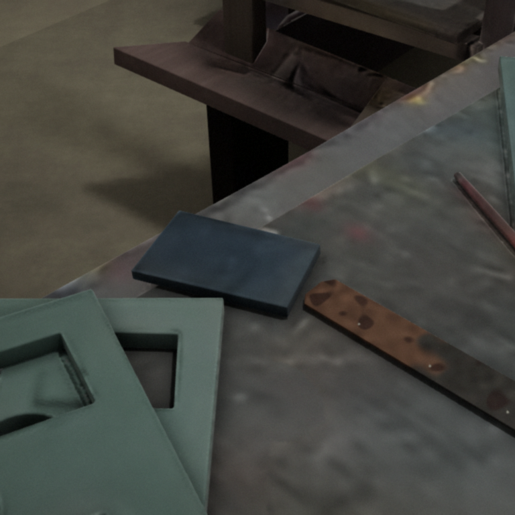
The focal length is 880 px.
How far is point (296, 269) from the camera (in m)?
0.323
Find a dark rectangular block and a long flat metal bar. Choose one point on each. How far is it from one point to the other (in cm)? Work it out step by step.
Dark rectangular block: pixel (267, 285), depth ≈ 31.6 cm
Long flat metal bar: pixel (477, 382), depth ≈ 28.9 cm
Gap in the image plane ≈ 7.7 cm
Depth gap = 31.6 - 28.9 = 2.7 cm
Straight-line distance = sqrt(gap in the image plane^2 + depth gap^2) = sqrt(7.7^2 + 2.7^2) = 8.2 cm
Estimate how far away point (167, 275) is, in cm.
31.9
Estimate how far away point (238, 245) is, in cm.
33.3
